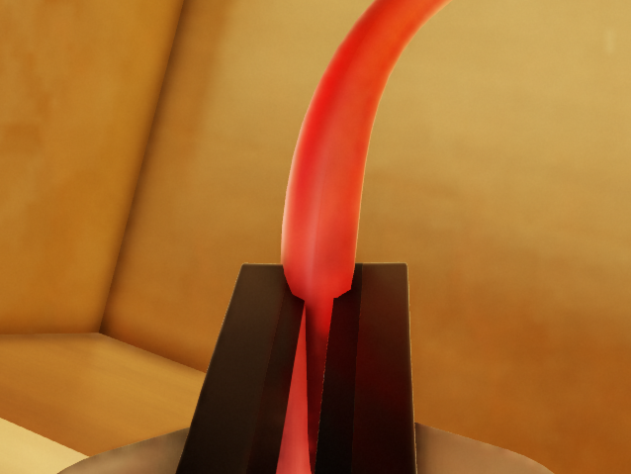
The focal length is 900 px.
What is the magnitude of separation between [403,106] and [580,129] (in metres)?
0.039

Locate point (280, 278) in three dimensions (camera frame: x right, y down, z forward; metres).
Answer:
(-0.003, 0.004, 0.089)

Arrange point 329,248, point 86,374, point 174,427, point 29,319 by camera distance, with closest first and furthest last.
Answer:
point 329,248 < point 174,427 < point 86,374 < point 29,319

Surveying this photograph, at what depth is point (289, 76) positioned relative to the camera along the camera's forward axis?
20.8 centimetres

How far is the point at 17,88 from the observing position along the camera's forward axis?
18.7 centimetres

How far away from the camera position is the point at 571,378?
173mm

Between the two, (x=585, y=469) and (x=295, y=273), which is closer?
(x=295, y=273)

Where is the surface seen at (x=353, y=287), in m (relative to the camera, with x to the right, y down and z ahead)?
(0.004, 0.005, 0.086)

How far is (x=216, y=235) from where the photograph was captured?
21.3 cm

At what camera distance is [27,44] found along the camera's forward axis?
0.186 metres

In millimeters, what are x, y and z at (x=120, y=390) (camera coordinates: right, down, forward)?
(-38, 30, 179)

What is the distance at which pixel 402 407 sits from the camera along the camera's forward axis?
6.9cm

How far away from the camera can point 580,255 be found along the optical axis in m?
0.174

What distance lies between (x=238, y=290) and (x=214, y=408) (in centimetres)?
1.8

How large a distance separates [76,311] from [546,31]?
12.5cm

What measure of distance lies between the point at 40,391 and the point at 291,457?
0.336ft

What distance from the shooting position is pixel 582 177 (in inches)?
6.91

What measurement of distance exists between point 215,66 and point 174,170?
2.7 cm

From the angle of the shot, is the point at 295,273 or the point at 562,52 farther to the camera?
the point at 562,52

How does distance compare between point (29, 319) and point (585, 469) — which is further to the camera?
point (29, 319)

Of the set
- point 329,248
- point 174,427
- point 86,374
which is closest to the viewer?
point 329,248

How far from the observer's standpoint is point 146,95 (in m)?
0.220
